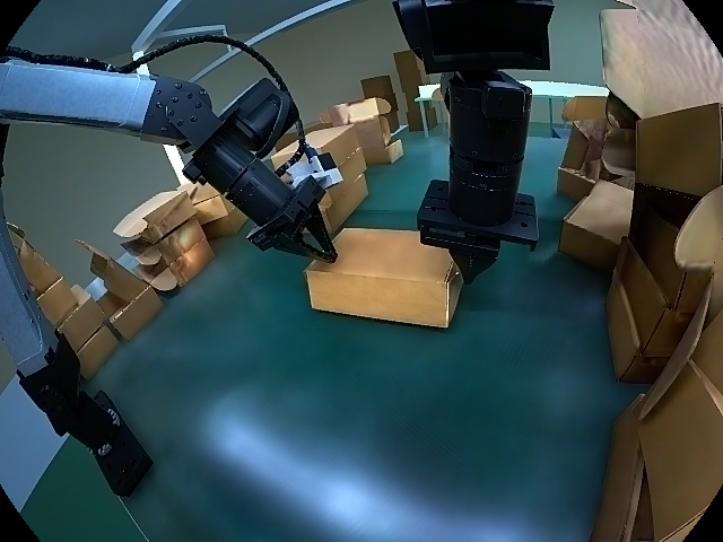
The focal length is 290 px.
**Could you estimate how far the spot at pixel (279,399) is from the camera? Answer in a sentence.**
The distance between the lens and the spot at pixel (279,399) is 0.284 m.

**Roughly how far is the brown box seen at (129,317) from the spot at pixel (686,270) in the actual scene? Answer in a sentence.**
The straight-line distance between the brown box seen at (129,317) and the spot at pixel (686,270) is 0.707 m.

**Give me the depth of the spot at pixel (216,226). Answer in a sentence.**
The picture puts the spot at pixel (216,226) at a depth of 0.685 m.

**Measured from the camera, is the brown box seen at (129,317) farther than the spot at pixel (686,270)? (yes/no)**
Yes.

